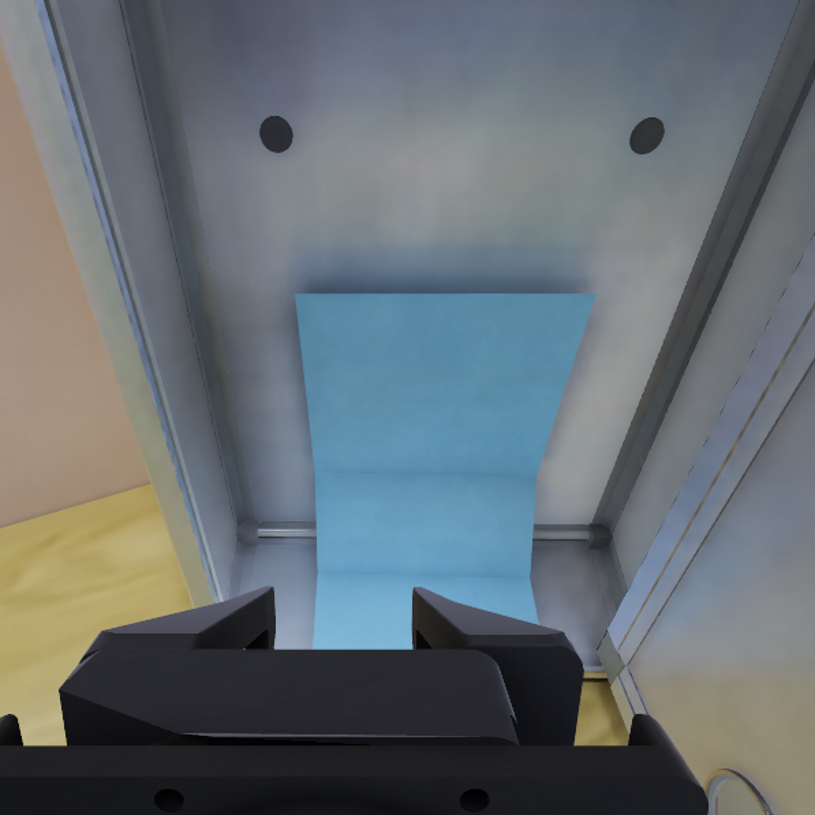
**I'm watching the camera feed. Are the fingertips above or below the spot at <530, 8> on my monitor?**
Below.

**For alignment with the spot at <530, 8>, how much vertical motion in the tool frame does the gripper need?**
Up: 157 mm.

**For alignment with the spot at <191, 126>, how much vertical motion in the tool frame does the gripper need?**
Up: 131 mm.

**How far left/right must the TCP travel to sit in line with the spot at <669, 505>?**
Right: 131 mm.

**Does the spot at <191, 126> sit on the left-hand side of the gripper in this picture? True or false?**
True.

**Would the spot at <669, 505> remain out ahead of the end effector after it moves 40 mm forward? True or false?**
True.

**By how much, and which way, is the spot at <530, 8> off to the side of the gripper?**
Right: 51 mm.

